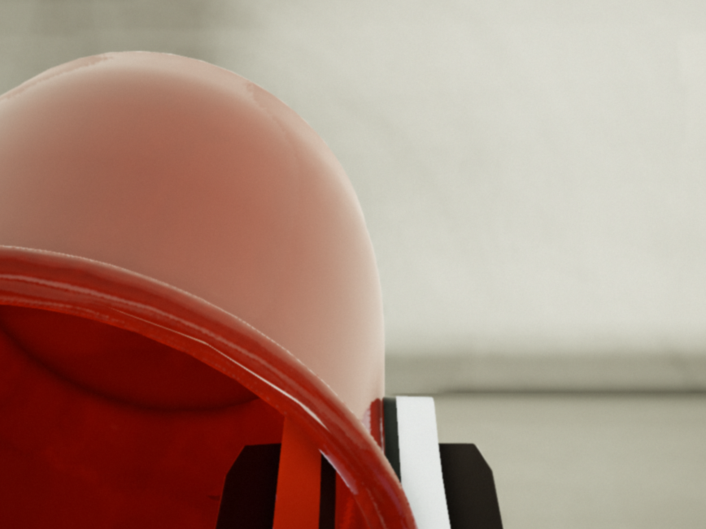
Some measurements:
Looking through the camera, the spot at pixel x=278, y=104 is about sixteen centimetres away.
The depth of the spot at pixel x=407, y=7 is twenty-three centimetres.
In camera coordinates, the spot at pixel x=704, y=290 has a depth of twenty-seven centimetres.
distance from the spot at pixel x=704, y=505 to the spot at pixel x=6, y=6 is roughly twenty-two centimetres
